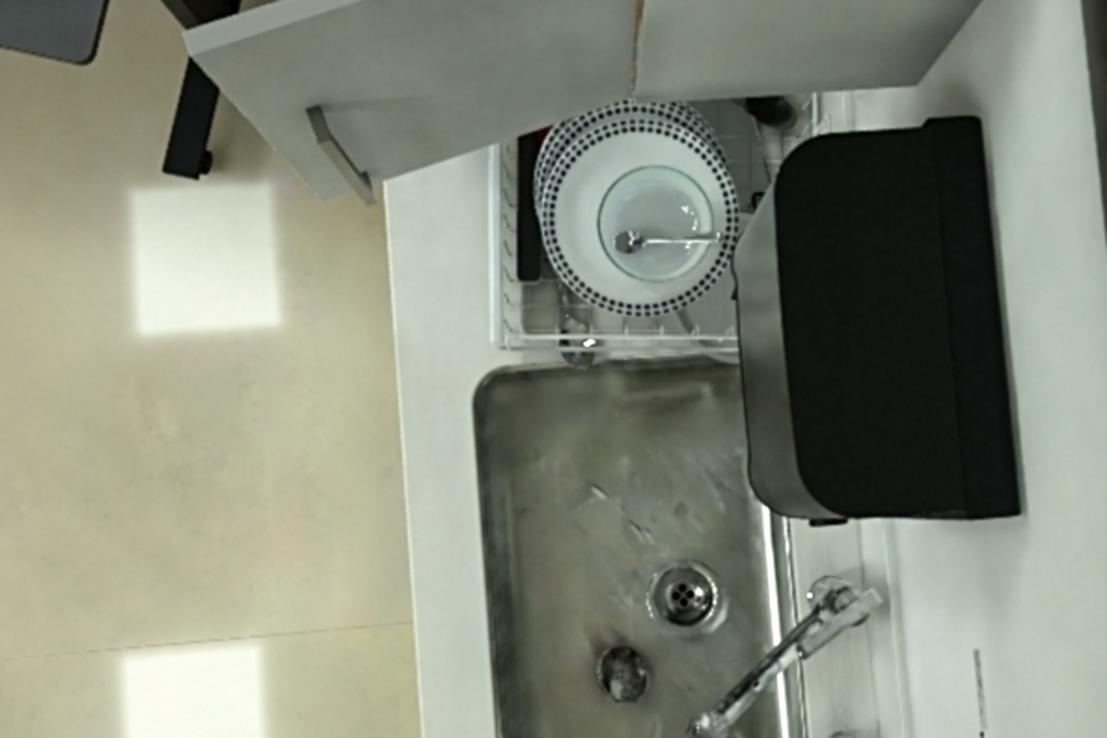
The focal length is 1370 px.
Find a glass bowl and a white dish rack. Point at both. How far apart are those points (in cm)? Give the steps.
Glass bowl: pixel (638, 198), depth ~ 182.5 cm
White dish rack: pixel (701, 323), depth ~ 190.7 cm
Difference across the image ~ 18.3 cm
Depth difference = 190.7 - 182.5 = 8.2 cm
Straight-line distance = sqrt(difference across the image**2 + depth difference**2) = sqrt(18.3**2 + 8.2**2) = 20.1 cm
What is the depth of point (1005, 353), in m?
1.223
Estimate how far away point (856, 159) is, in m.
1.213
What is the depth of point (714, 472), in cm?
203.7
